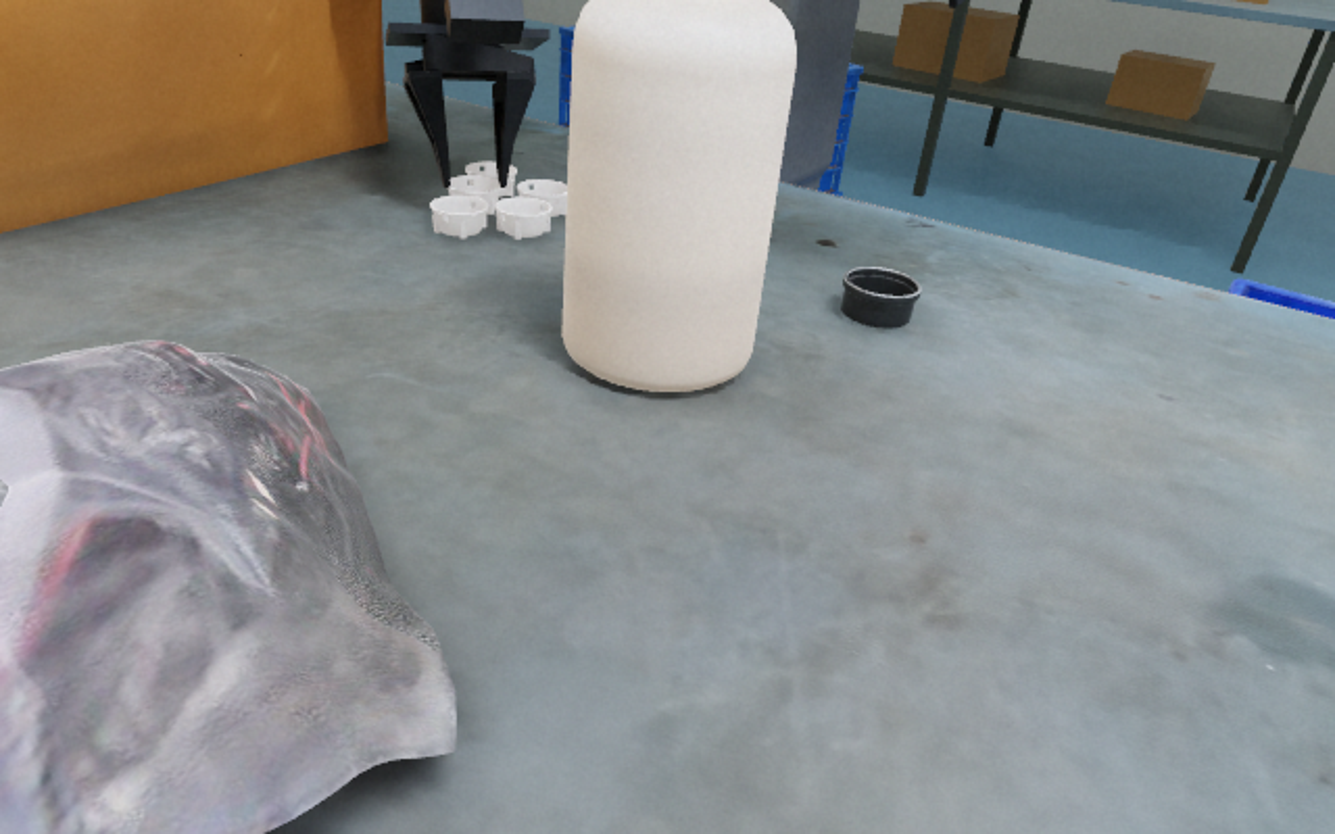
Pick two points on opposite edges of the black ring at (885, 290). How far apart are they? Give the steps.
True size ≈ 4.3 cm
Opposite edges: (843, 292), (915, 302)
Size in pixels = √((915 − 843)² + (302 − 292)²) = 73 px
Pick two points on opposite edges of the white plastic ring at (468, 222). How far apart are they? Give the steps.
True size ≈ 3.5 cm
Opposite edges: (432, 216), (486, 216)
Size in pixels = 486 − 432 = 54 px
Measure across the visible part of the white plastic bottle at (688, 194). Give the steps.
True size ≈ 9.7 cm
Opposite edges: (567, 190), (775, 198)
Size in pixels = √((775 − 567)² + (198 − 190)²) = 208 px
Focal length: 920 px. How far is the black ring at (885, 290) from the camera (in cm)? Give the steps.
Distance = focal length × true size / size in pixels = 920 × 4.3 / 73 = 54.2 cm
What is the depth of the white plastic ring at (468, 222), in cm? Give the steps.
Distance = focal length × true size / size in pixels = 920 × 3.5 / 54 = 59.6 cm
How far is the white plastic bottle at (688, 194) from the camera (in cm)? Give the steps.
Distance = focal length × true size / size in pixels = 920 × 9.7 / 208 = 42.9 cm
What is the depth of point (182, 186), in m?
0.65
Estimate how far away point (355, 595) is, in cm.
28.9
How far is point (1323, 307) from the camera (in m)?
1.24
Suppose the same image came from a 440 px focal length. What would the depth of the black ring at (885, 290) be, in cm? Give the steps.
Distance = focal length × true size / size in pixels = 440 × 4.3 / 73 = 25.9 cm
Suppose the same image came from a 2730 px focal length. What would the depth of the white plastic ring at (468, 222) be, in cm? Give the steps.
Distance = focal length × true size / size in pixels = 2730 × 3.5 / 54 = 176.9 cm
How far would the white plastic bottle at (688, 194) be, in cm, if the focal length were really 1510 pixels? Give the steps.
Distance = focal length × true size / size in pixels = 1510 × 9.7 / 208 = 70.4 cm
